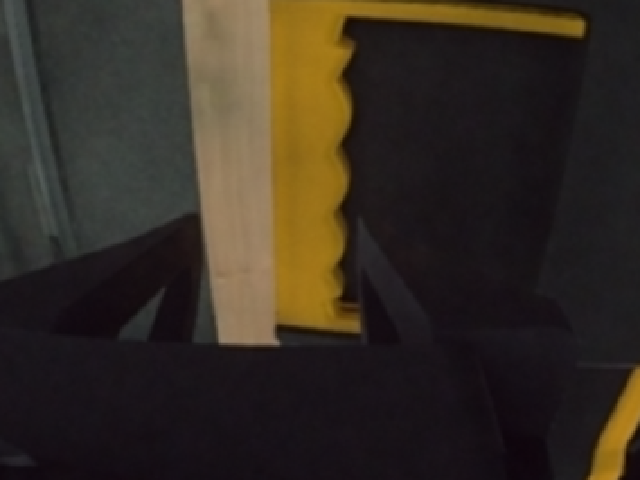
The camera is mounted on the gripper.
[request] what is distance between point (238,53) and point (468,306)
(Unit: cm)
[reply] 45.9
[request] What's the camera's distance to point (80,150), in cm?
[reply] 128.6
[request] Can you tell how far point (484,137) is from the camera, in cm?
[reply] 17.0
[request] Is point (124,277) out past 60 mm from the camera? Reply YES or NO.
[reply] YES
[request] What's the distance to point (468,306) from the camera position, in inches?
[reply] 2.9
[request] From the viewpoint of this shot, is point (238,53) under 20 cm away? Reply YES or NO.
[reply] NO
